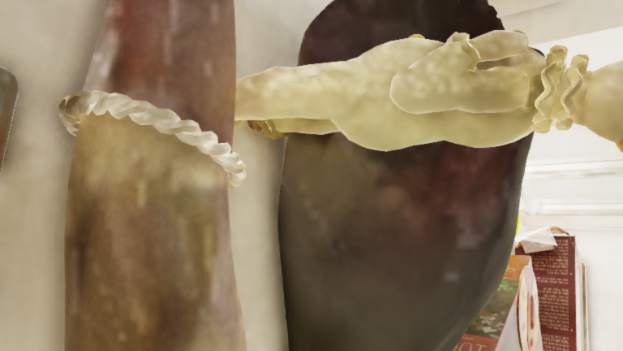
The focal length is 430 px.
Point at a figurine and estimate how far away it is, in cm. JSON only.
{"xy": [445, 81], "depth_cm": 11.7}
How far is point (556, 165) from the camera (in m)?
0.56
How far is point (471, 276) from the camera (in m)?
0.22
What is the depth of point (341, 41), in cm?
21.1
